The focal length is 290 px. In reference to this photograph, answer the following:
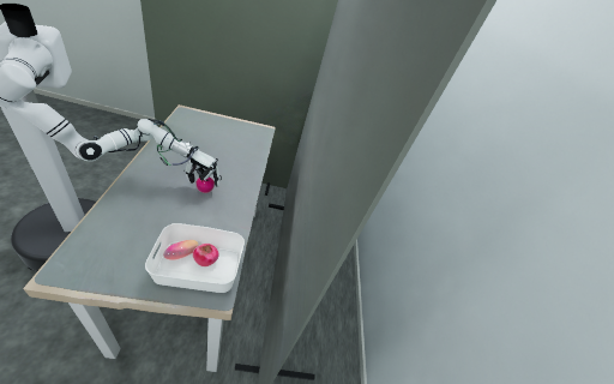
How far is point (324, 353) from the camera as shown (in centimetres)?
167.6

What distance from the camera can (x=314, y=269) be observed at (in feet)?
2.268

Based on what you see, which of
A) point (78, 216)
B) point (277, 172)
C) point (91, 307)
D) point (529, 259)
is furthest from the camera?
point (277, 172)

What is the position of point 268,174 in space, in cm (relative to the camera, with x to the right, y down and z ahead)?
(-34.0, -15.2, 251.5)

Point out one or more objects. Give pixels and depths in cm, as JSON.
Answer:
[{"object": "white box", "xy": [220, 279], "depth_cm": 101.8}, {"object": "red persimmon", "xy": [200, 252], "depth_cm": 100.1}]

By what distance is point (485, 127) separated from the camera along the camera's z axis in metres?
1.101

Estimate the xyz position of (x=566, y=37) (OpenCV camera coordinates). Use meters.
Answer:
(0.757, -0.449, 0.840)

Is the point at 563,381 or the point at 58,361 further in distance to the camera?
the point at 58,361

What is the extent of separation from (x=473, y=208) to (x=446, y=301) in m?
0.365

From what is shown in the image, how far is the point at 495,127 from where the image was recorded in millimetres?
1043

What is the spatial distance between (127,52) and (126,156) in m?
0.874

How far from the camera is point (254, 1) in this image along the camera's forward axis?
5.439 ft

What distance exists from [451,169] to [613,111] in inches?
23.48

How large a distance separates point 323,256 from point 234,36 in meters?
1.668

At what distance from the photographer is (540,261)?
0.760 m

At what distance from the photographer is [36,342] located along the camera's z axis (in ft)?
4.568

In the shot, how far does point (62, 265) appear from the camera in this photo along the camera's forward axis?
0.924m

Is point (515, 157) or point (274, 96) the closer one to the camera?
point (515, 157)
